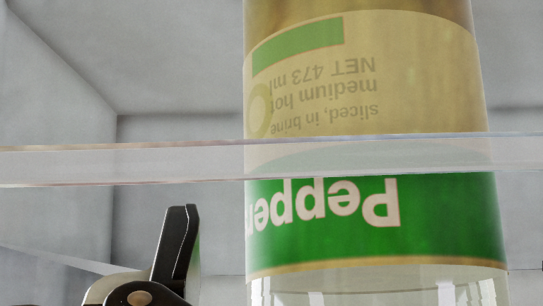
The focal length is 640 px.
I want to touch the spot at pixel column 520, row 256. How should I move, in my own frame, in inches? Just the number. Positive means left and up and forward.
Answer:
[-4.4, -3.5, 5.2]
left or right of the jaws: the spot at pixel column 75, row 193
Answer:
left
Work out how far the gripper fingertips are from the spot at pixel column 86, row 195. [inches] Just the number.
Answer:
6.8
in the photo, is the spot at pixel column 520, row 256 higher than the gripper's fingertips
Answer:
no
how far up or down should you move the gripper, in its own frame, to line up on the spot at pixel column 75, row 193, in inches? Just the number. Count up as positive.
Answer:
-1.7
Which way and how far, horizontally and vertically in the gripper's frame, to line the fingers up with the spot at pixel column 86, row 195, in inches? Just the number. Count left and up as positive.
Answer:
[4.1, -1.9]
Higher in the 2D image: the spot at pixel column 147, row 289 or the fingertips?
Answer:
the fingertips
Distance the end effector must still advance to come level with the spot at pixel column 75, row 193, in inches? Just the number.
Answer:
4.6
